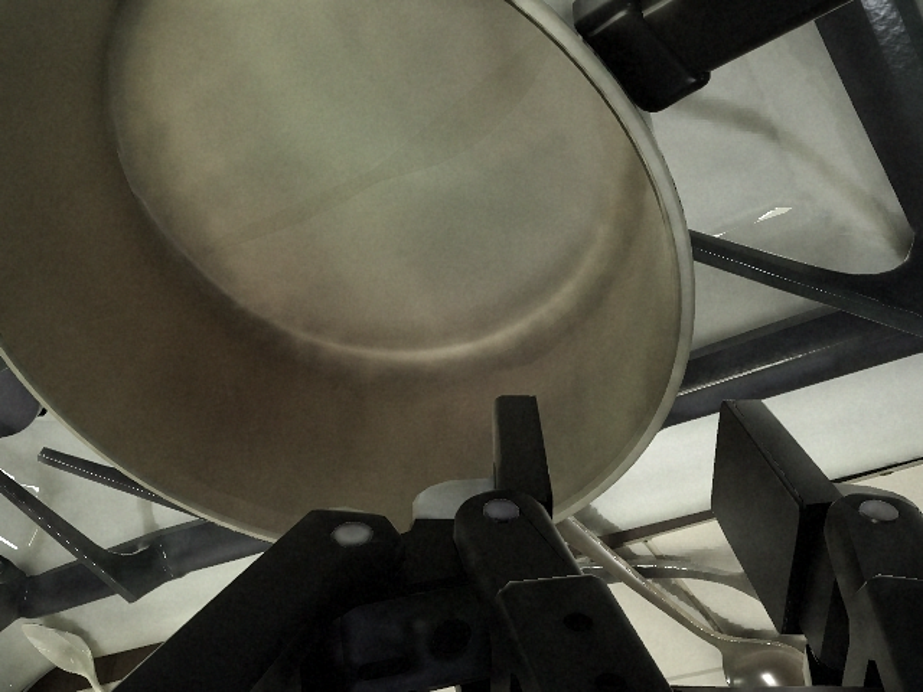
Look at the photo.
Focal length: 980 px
In the wrist-mounted camera's frame, is an up or a down shift needed to point at the white spoon at pixel (51, 645)? Down
In the wrist-mounted camera's frame, is an up or a down shift needed to point at the large silver spoon at pixel (743, 658)? Down
In the wrist-mounted camera's frame, is an up or a down shift needed to point at the surface at (659, 45)? Up
In the wrist-mounted camera's frame, is an up or a down shift needed to point at the surface at (397, 179)? Up
How far do the fingertips need to slide left or right to match up with the large silver spoon at pixel (743, 658)? Right: 0.081 m
which way to nudge the arm for the white spoon at pixel (51, 645), left or right Left
What is the fingertip distance to the surface at (619, 375)? About 0.048 m
would 0.08 m of forward travel leave the gripper short of the large silver spoon at pixel (743, 658)
Reply YES or NO. YES
